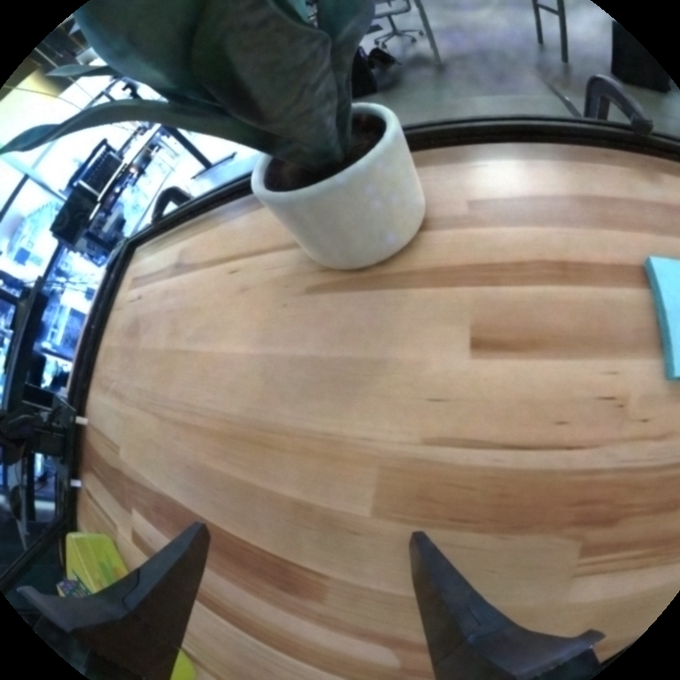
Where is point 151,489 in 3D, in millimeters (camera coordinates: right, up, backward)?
(-180, -142, -212)

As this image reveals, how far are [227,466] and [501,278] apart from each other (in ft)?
0.719

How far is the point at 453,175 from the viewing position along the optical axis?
188mm

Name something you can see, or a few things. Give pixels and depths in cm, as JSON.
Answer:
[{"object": "potted plant", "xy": [274, 71], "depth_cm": 6.3}]

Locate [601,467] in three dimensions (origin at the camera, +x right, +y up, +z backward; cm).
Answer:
(13.1, -6.4, -9.4)

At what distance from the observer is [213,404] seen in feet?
0.685

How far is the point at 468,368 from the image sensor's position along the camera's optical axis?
0.469 feet

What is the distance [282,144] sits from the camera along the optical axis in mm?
118

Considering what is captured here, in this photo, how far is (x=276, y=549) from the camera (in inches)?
5.87

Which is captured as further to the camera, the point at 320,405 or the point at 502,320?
the point at 320,405

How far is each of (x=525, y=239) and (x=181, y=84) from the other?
196 millimetres

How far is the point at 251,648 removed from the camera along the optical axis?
123 millimetres

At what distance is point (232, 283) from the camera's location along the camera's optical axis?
247 millimetres

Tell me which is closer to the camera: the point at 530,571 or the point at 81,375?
the point at 530,571

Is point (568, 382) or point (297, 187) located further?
point (297, 187)

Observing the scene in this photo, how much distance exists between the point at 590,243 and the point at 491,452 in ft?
0.470

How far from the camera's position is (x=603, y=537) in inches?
3.11

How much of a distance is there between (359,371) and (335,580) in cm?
12.8
